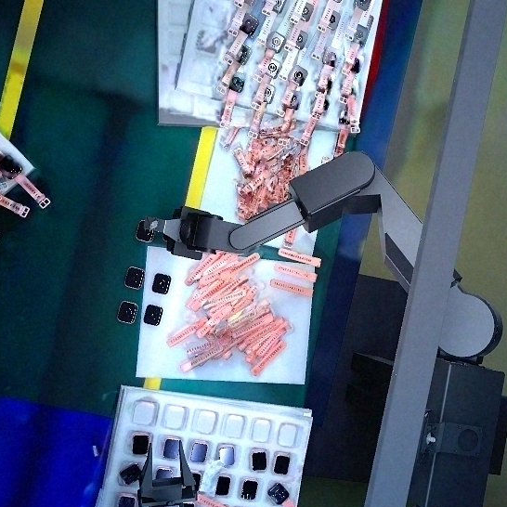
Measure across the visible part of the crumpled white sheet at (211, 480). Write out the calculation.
Actual span ≈ 8.0 cm
Opposite edges: (208, 495), (218, 459)
Span in pixels = √((218 - 208)² + (495 - 459)²) = 37 px
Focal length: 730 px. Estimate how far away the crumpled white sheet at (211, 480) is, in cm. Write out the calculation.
Depth = focal length × actual span / span in pixels = 730 × 8.0 / 37 = 157.8 cm
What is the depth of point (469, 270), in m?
2.530
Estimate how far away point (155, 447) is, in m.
1.555
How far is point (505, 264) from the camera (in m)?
2.565
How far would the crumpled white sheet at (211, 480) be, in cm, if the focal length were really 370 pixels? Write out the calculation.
Depth = focal length × actual span / span in pixels = 370 × 8.0 / 37 = 80.0 cm
